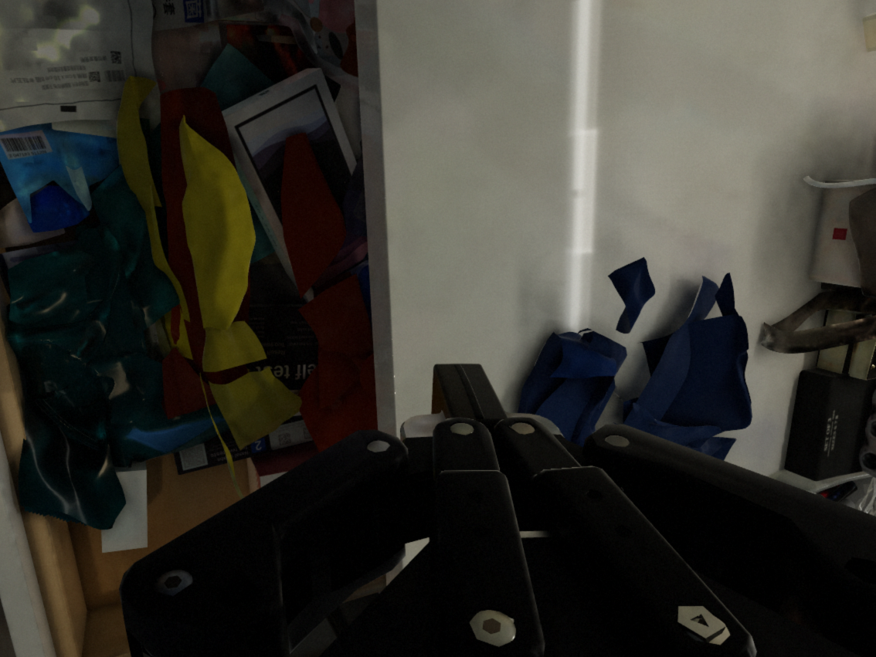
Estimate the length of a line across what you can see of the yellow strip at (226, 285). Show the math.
Real size: about 16.2 cm
Edge pixels: (208, 142), (237, 365)
Apparent size = sqrt((237 - 208)^2 + (365 - 142)^2) = 225 px
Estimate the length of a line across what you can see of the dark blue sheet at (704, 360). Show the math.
Real size: about 9.5 cm
Edge pixels: (640, 342), (744, 371)
Apparent size = sqrt((744 - 640)^2 + (371 - 342)^2) = 108 px
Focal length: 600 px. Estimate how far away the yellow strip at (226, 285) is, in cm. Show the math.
Depth = focal length * real size / apparent size = 600 * 16.2 / 225 = 43.2 cm
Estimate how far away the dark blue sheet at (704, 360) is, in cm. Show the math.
Depth = focal length * real size / apparent size = 600 * 9.5 / 108 = 52.8 cm
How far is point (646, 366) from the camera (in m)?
0.540
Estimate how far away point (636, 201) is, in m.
0.493
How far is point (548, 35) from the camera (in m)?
0.428
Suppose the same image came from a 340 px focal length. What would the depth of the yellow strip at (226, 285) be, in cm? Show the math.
Depth = focal length * real size / apparent size = 340 * 16.2 / 225 = 24.5 cm
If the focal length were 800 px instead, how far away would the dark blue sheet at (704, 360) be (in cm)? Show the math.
Depth = focal length * real size / apparent size = 800 * 9.5 / 108 = 70.4 cm
